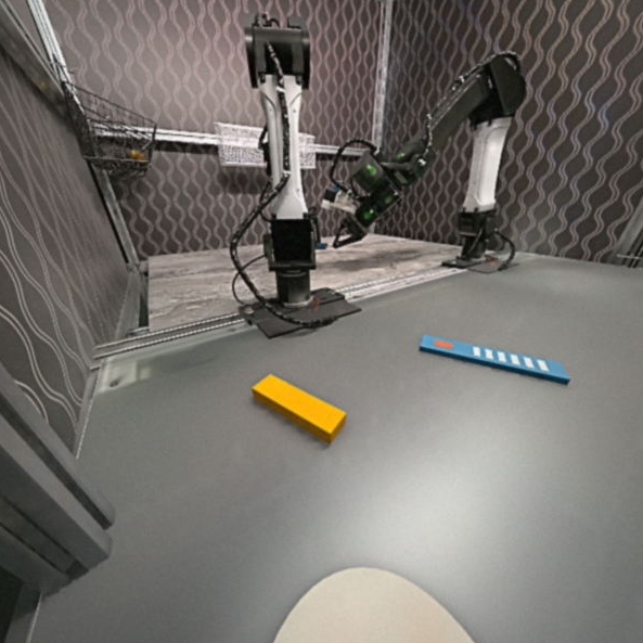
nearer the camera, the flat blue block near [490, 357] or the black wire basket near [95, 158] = flat blue block
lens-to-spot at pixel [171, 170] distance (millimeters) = 914
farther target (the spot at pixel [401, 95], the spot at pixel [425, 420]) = spot at pixel [401, 95]
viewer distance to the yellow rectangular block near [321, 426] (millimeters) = 201
